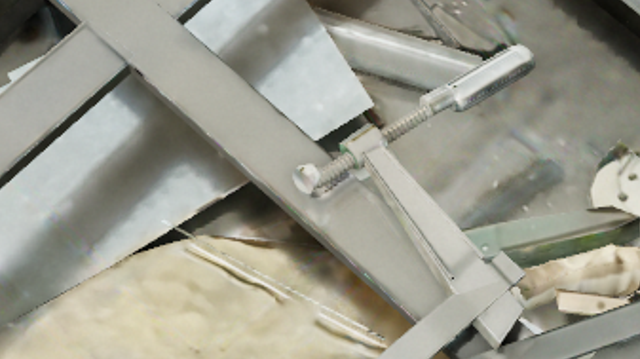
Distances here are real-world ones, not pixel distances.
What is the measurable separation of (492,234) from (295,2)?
0.283 metres

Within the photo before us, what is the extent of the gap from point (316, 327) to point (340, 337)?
2.3cm

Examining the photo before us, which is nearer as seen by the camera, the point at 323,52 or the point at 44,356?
the point at 44,356

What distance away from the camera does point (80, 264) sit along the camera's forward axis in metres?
1.434

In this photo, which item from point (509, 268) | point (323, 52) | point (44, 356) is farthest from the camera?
point (323, 52)

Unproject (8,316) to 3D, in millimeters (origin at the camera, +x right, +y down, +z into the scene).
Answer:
(-268, 118, 1421)

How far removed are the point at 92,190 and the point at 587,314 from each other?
45.1 cm

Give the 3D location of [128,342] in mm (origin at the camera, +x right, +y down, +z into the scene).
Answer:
(-164, 140, 1407)

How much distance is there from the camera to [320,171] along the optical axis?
117.4 cm

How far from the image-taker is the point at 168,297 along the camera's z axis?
1.429m

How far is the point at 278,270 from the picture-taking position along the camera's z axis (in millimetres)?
1440

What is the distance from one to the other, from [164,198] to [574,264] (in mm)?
369

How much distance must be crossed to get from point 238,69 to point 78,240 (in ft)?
0.693

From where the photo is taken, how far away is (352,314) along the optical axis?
1428 mm

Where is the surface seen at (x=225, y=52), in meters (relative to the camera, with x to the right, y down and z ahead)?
(-0.087, -0.117, 1.493)

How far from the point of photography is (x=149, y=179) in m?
1.457

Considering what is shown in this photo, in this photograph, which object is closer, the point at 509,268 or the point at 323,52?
the point at 509,268

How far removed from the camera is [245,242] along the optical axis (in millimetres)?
1453

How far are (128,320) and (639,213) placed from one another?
473 mm

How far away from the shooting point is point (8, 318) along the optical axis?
4.661 ft

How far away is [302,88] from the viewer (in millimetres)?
1482

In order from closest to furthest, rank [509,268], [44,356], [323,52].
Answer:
[509,268] < [44,356] < [323,52]
